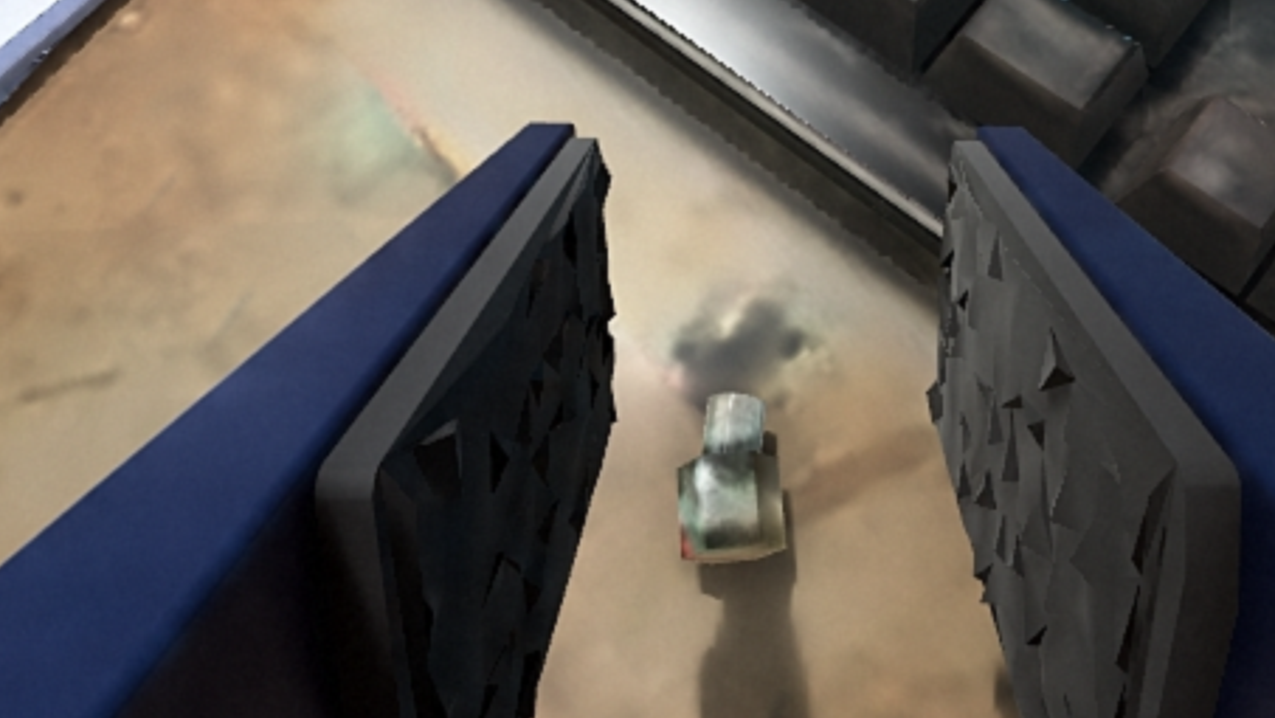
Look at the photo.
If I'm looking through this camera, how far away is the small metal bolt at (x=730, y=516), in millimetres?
about 119mm

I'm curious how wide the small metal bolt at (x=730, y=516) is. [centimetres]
about 1.2cm

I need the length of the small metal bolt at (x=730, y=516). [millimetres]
about 19mm

